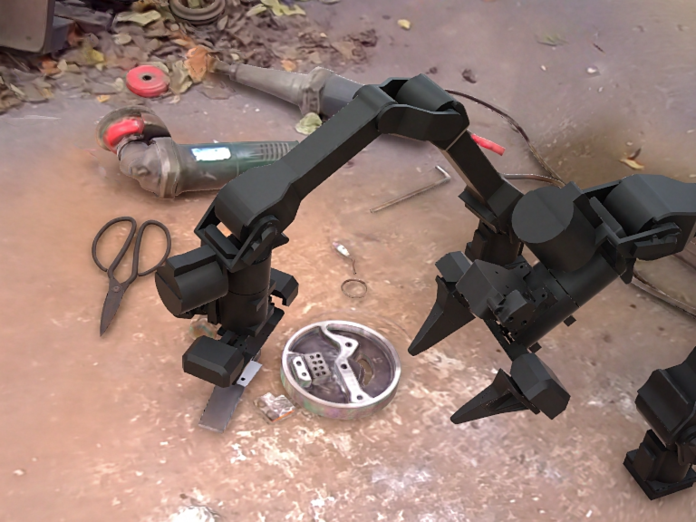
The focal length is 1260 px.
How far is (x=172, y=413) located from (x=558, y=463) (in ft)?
1.53

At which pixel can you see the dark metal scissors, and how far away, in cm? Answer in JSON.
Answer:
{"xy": [112, 297], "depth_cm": 162.6}

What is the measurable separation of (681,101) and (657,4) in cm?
32.7

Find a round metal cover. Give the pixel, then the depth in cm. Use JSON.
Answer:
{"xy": [332, 378], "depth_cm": 156.1}

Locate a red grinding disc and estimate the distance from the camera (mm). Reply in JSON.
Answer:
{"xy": [153, 76], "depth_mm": 1995}

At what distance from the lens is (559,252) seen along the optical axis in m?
1.10

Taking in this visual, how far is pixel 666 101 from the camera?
213.7cm

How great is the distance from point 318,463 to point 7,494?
0.35 meters

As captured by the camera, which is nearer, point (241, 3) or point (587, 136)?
point (587, 136)

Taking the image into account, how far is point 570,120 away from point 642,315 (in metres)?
0.46

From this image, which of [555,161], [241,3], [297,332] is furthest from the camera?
[241,3]

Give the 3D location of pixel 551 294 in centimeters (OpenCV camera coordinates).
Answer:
(18.4, 3.0, 114.2)

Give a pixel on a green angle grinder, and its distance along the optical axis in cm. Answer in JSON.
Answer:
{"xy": [200, 169], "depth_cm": 177.9}

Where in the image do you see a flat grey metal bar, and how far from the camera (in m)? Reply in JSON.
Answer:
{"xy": [212, 415], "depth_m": 1.503}

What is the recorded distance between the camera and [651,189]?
1147 millimetres

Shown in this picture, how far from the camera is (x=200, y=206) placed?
5.896 feet

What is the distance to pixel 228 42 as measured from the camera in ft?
6.95

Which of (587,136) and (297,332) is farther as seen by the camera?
(587,136)

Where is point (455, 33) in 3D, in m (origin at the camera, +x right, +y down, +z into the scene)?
(0.190, -0.402, 2.230)

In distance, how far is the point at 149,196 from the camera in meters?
1.80

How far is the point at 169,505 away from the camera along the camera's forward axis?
140.4 centimetres

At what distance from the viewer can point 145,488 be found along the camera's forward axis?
141.8 cm

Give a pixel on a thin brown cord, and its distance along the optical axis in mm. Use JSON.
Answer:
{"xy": [544, 165], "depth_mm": 1941}
